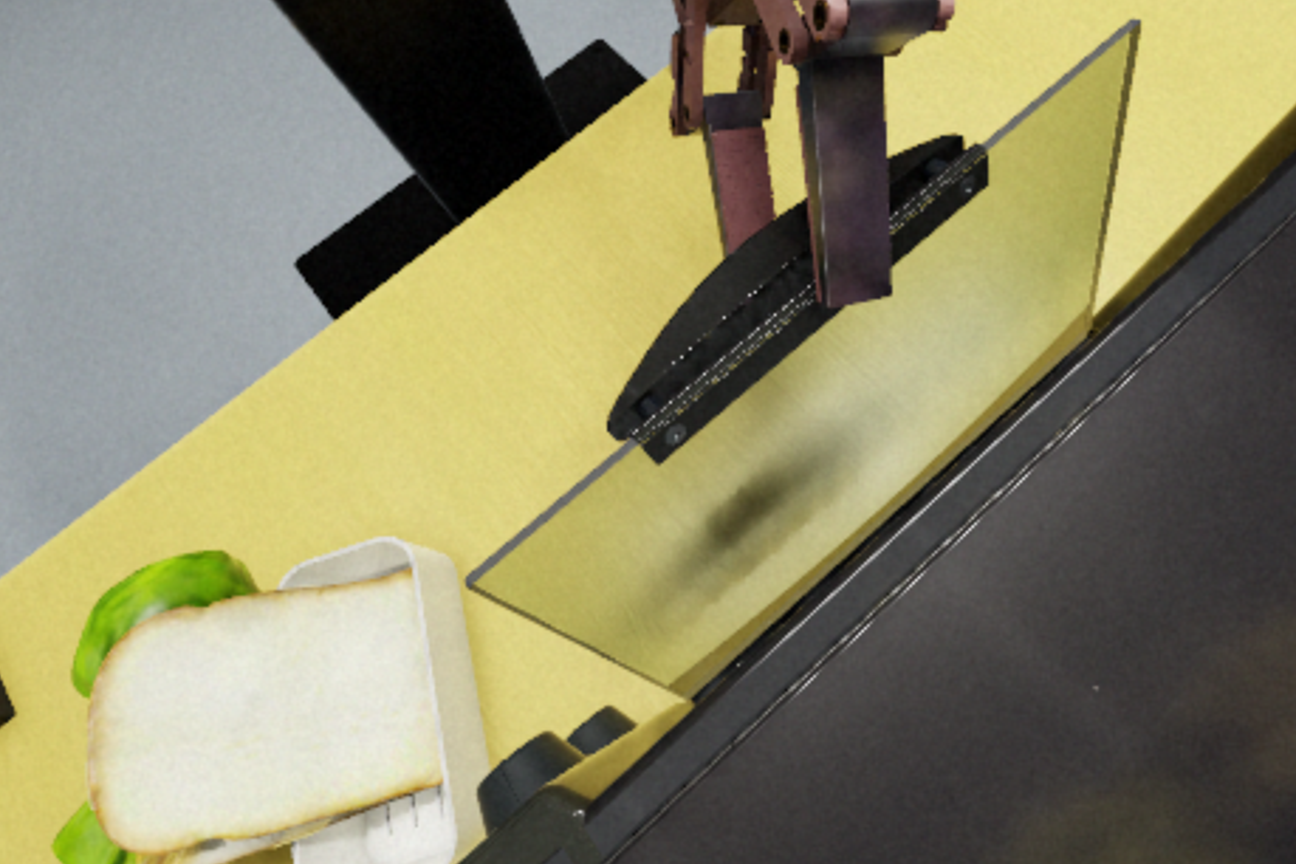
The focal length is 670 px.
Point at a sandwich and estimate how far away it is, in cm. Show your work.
Position in the image: (295, 724)
Opposite edges: (208, 550), (253, 852)
Size in pixels = √((253 − 208)² + (852 − 550)²) = 305 px
Actual size ≈ 13.0 cm
Distance from the camera = focal length × actual size ÷ size in pixels = 670 × 13.0 ÷ 305 = 28.6 cm
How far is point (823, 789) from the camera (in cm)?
14.7
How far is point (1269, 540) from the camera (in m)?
0.153
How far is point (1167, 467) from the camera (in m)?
0.160
